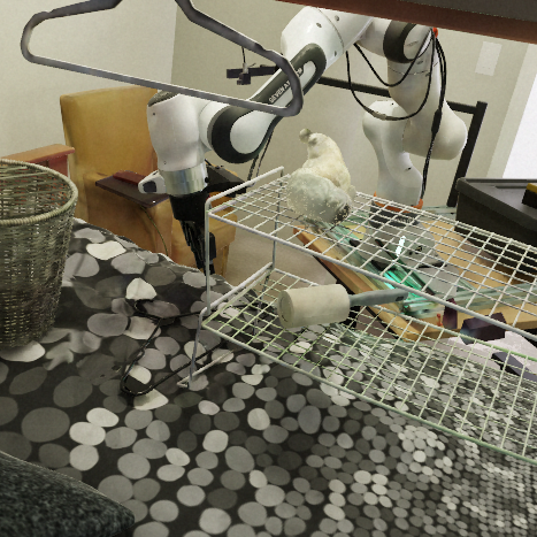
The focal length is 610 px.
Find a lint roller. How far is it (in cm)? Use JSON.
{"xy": [324, 311], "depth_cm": 96.2}
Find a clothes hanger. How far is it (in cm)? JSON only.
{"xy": [289, 70], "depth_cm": 72.0}
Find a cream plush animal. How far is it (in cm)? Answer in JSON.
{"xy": [325, 192], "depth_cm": 83.5}
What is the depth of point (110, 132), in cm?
249.3
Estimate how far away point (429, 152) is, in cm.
136.8
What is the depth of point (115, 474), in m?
0.884
